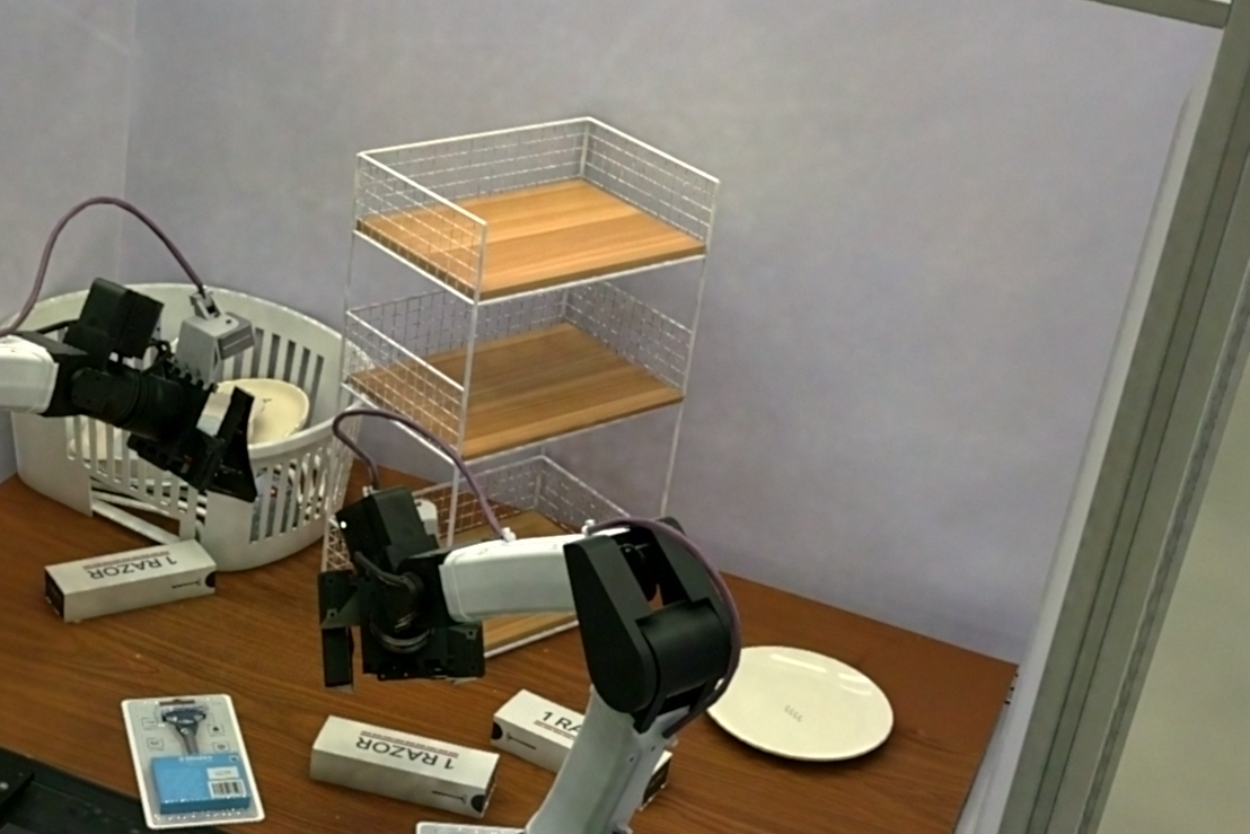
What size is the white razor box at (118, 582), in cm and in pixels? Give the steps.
Physical span: about 17.5 cm
Edges: (45, 596), (215, 565)
Span in pixels = sqrt((215 - 45)^2 + (596 - 565)^2) = 173 px
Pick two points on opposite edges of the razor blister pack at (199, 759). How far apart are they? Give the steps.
Physical span: about 10.7 cm
Edges: (135, 773), (245, 749)
Span in pixels = sqrt((245 - 135)^2 + (773 - 749)^2) = 113 px
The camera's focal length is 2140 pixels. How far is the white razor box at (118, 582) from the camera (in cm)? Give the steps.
Distance = focal length * physical span / span in pixels = 2140 * 17.5 / 173 = 216.5 cm
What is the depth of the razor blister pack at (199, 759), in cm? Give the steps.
Distance = focal length * physical span / span in pixels = 2140 * 10.7 / 113 = 202.6 cm
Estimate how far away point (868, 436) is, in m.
2.269
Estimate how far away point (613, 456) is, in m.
2.399
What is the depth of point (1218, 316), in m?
1.013
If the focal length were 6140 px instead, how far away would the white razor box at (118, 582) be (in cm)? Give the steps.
Distance = focal length * physical span / span in pixels = 6140 * 17.5 / 173 = 621.1 cm
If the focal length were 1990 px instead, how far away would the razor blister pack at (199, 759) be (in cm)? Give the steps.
Distance = focal length * physical span / span in pixels = 1990 * 10.7 / 113 = 188.4 cm
